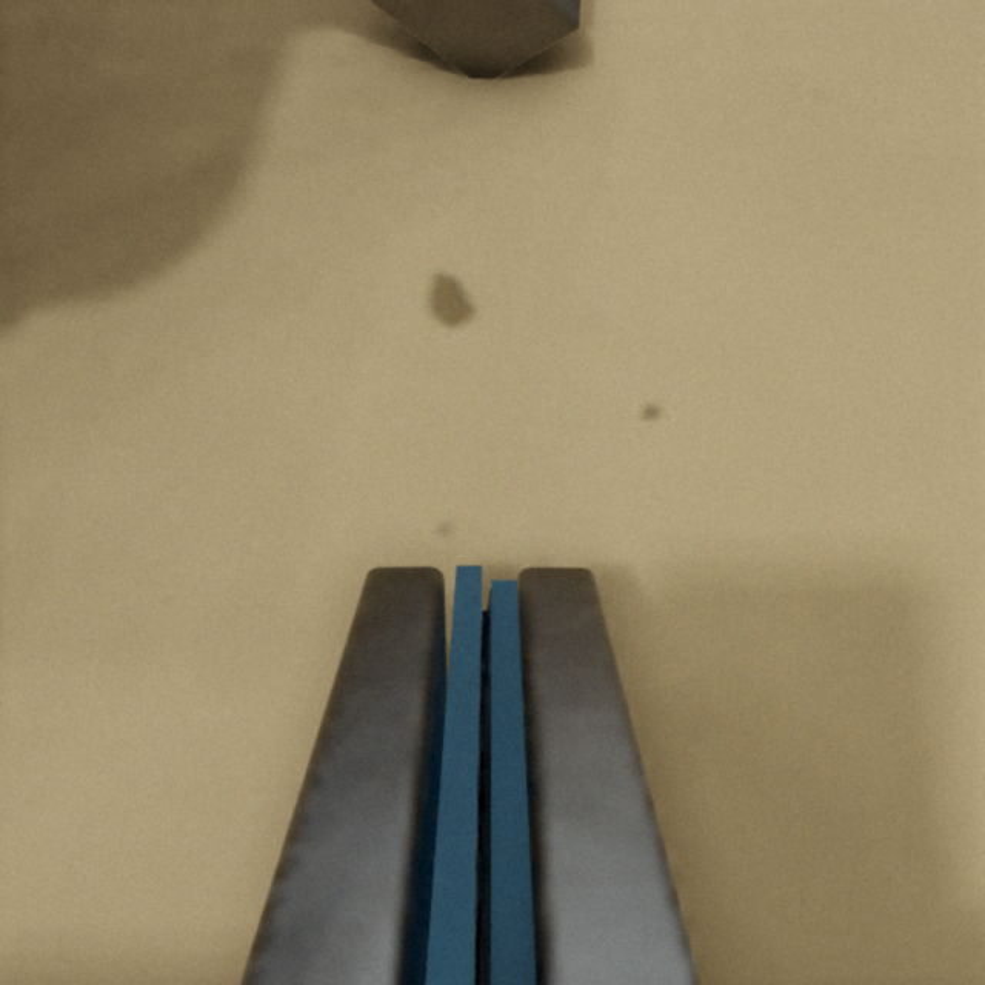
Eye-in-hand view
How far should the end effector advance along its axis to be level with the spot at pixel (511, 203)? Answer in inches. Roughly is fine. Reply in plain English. Ignoring sideways offset, the spot at pixel (511, 203) is ahead of the fingertips along the tool axis by 3 in.
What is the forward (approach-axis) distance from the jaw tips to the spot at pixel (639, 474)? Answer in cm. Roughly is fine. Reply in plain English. Moving straight along its axis, the tool tip reaches the level of the spot at pixel (639, 474) after 4 cm.
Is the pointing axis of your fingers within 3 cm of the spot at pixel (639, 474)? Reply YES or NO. YES
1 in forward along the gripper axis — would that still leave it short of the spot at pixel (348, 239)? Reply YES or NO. YES
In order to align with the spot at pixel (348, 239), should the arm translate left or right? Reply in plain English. The spot at pixel (348, 239) is positioned to the gripper's left.
